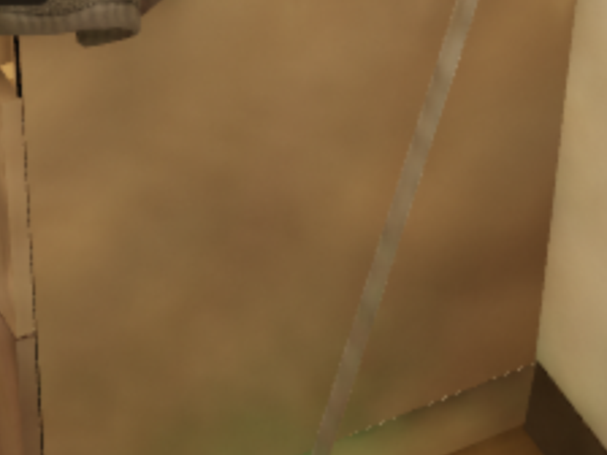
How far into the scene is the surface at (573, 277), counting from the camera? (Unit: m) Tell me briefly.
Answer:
Maybe 2.95 metres.
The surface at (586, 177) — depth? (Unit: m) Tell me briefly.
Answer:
About 2.85 metres from the camera.
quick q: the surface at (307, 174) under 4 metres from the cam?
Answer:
Yes
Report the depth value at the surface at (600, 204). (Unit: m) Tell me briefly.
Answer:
2.85 metres or so.
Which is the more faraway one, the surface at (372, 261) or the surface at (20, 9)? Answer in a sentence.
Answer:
That would be the surface at (372, 261).
